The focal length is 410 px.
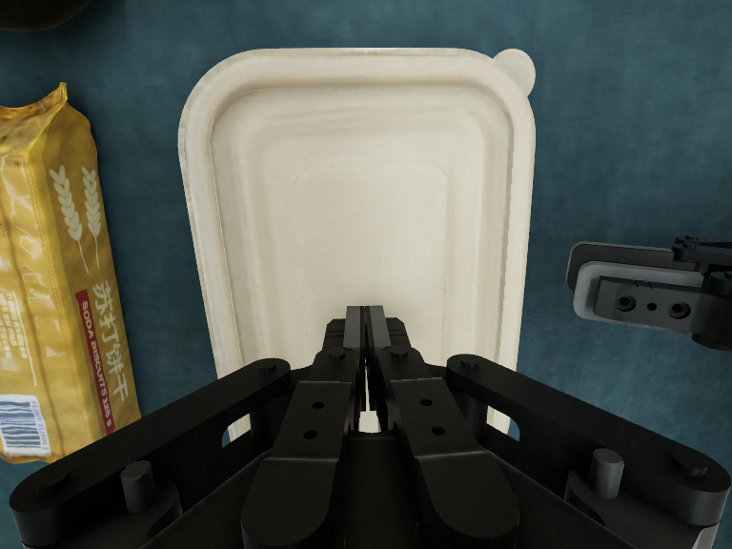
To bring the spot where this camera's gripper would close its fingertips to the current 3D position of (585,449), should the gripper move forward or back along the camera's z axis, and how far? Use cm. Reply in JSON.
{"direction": "back", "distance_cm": 7.1}

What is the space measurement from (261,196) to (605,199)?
17.8 centimetres

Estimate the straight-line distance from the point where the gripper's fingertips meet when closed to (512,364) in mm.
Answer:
71

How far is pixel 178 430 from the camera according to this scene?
8.5 cm

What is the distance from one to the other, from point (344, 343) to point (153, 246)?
0.148 meters

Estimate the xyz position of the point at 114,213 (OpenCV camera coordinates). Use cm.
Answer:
(-13.1, -3.2, 21.5)

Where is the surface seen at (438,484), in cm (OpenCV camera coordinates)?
(1.1, 3.1, 6.1)

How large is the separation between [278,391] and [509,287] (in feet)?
0.345

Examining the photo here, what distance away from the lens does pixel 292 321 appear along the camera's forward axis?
15.9cm

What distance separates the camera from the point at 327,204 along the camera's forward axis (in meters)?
0.145

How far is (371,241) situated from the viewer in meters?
0.152

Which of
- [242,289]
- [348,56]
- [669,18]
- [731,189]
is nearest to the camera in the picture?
[348,56]

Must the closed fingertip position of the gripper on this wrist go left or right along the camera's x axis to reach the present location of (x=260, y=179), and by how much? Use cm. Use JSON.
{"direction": "left", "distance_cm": 3.6}

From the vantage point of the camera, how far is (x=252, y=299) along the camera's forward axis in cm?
15.8

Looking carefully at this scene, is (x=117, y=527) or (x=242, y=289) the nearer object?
(x=117, y=527)

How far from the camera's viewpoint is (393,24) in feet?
0.621

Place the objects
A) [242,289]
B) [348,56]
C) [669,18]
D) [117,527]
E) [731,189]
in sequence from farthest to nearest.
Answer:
1. [731,189]
2. [669,18]
3. [242,289]
4. [348,56]
5. [117,527]

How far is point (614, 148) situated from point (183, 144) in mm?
200

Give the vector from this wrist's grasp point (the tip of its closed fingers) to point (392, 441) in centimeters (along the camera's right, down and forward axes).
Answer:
(0.5, 1.0, -7.1)

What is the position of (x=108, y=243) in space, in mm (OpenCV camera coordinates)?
(-134, -16, 214)

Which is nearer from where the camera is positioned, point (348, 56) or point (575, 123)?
point (348, 56)

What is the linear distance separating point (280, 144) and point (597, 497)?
0.417ft

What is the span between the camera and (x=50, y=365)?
0.611ft

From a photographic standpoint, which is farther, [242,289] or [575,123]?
[575,123]

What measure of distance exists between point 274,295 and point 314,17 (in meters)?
0.130

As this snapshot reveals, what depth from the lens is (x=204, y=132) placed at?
5.23 inches

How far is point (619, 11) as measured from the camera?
0.620 feet
